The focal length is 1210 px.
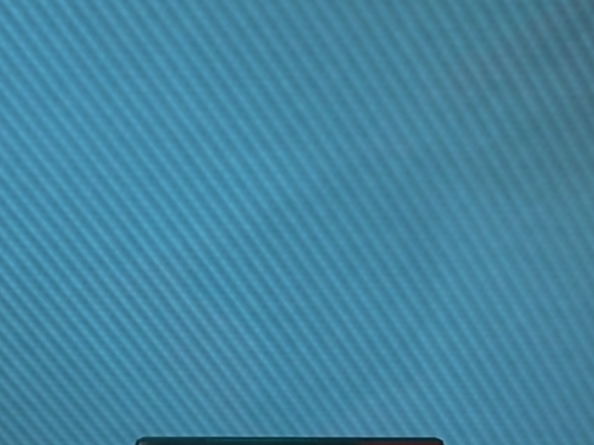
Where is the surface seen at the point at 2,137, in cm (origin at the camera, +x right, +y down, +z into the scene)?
(-4.6, -1.3, 18.7)

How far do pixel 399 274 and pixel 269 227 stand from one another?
0.023 m

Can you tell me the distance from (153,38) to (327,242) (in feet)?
0.144

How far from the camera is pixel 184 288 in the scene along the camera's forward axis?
201mm

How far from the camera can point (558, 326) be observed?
0.209m

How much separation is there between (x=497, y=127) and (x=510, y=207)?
1.4 centimetres

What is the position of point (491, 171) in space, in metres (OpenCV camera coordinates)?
(0.031, -0.008, 0.195)

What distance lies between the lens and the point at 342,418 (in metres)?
0.215

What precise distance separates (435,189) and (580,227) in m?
0.025

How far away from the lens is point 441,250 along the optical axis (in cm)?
20.1

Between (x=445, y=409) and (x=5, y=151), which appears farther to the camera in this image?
(x=445, y=409)

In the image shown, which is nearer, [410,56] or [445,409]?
[410,56]

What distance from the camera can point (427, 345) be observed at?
0.209m

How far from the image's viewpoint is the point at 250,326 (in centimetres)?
20.5

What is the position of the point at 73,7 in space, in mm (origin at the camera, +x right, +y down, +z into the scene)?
(-33, -32, 178)

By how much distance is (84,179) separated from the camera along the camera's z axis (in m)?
0.191

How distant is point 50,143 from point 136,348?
4.0cm

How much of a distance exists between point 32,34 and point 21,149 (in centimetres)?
1.9

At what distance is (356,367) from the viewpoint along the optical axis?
0.690ft

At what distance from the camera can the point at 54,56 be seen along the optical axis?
182 mm

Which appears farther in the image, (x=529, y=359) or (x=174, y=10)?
(x=529, y=359)
